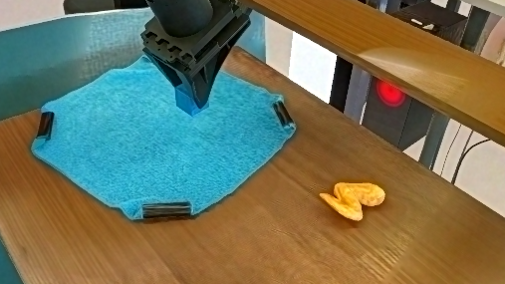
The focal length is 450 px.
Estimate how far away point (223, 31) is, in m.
0.498
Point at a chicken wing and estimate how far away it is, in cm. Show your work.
Location: (350, 208)
Endpoints: (326, 201), (382, 201)
Size in the image = 382 - 326 = 56 px
Real size ≈ 6.4 cm
Distance = focal length · real size / size in the image = 450 · 6.4 / 56 = 51.4 cm
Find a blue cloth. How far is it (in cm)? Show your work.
Location: (112, 119)
Endpoints: (74, 182), (259, 86)
Size in the image = √((259 - 74)² + (182 - 86)²) = 208 px
Real size ≈ 28.5 cm
Distance = focal length · real size / size in the image = 450 · 28.5 / 208 = 61.7 cm
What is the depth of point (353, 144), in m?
0.598
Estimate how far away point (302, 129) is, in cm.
61.5
